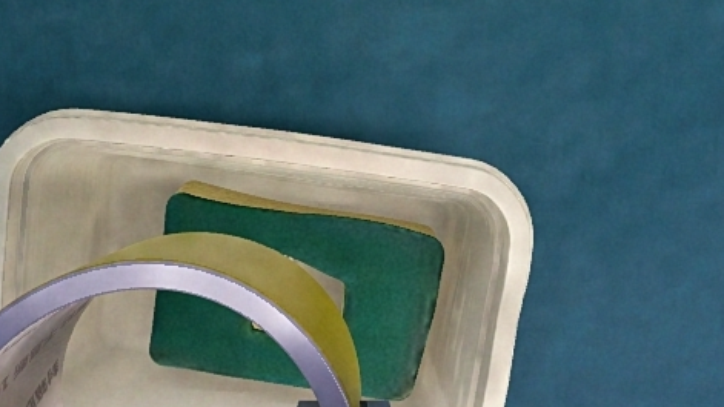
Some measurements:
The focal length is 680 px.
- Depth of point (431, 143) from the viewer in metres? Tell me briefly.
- Depth: 0.284 meters.
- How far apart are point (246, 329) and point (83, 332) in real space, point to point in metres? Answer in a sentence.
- It's about 0.072 meters.
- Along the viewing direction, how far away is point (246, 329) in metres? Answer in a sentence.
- I'd say 0.263 meters.
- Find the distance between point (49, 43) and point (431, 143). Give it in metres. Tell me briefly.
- Estimated: 0.162 meters.
